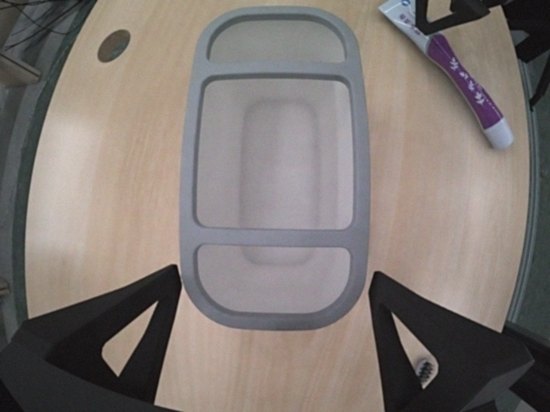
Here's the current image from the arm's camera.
A string stretched from the toothbrush holder @ x=267, y=195 to the surface at x=87, y=254 would measure 19.8 centimetres.
Of the surface at x=87, y=254 and the surface at x=417, y=304, the lower depth value goes to the surface at x=417, y=304.
Of the surface at x=55, y=80 and the toothbrush holder @ x=267, y=195, the more remote from the camera is the surface at x=55, y=80.
The surface at x=149, y=293 sits 8.6 centimetres from the camera.
The surface at x=327, y=392 has a depth from the camera of 20.9 centimetres.
The depth of the surface at x=379, y=162 is 21.3 centimetres.
The distance separating the surface at x=55, y=80 and the surface at x=379, y=162 is roughly 145.4 centimetres.
